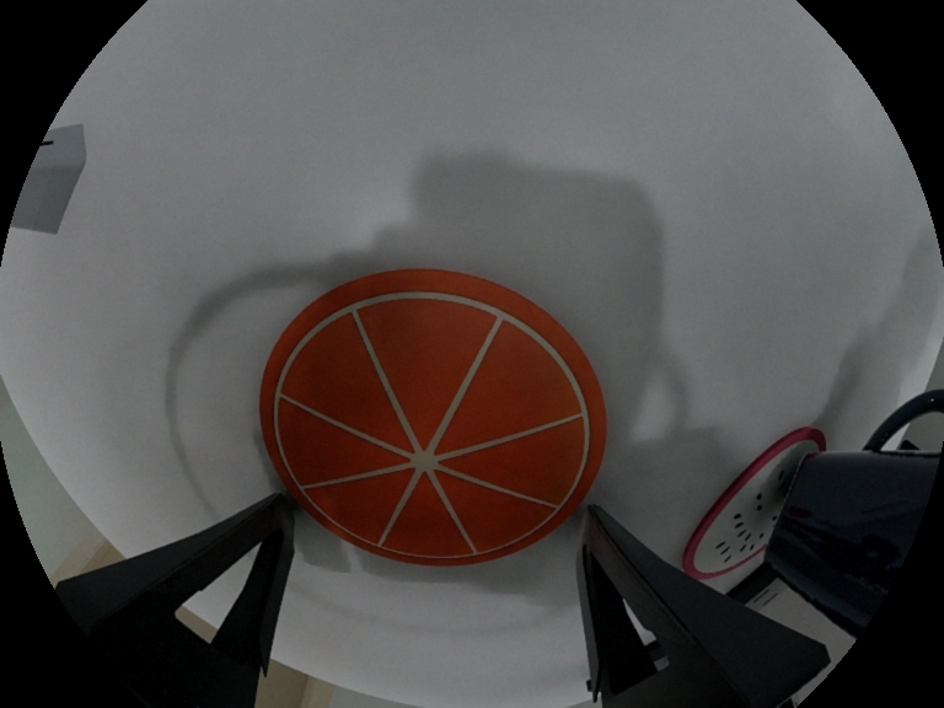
Should the TCP slide left or right to align with the spot at <643, 477>?
=> Right, as far as I can tell.
Should the TCP slide left or right to align with the spot at <216, 236>?
=> Left, as far as I can tell.
Should the TCP slide left or right to align with the spot at <520, 81>?
=> Right, as far as I can tell.
Vertically, in the gripper's view, how far is the spot at <520, 81> from the jaws' center line? I need it in cm. No need to be exact.
=> 12 cm up.
Check the wrist cam and decide if the hand goes up or down to aim at the spot at <643, 477>.
=> Needs to go up.
Teleop question: on the wrist feed, do I drive up or down to aim at the spot at <216, 236>?
=> That's a move up.
If the end effector travels 2 cm straight along where it's pointed, does it stop short of the spot at <216, 236>?
=> nope
